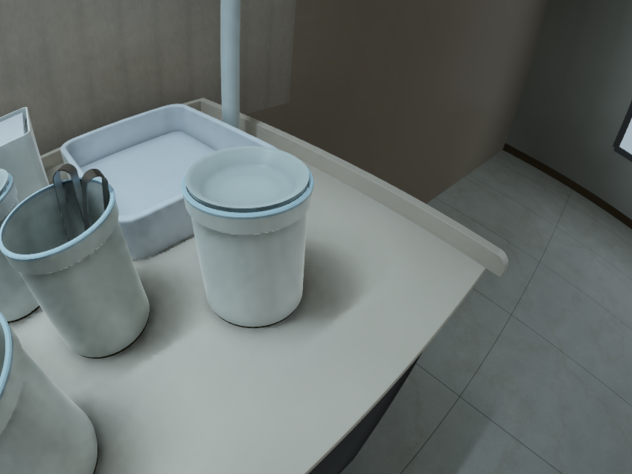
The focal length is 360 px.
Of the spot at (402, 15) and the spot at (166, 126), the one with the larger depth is the spot at (402, 15).
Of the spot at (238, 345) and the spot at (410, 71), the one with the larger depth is the spot at (410, 71).
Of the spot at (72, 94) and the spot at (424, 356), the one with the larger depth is the spot at (424, 356).
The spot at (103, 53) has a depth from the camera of 55 centimeters.
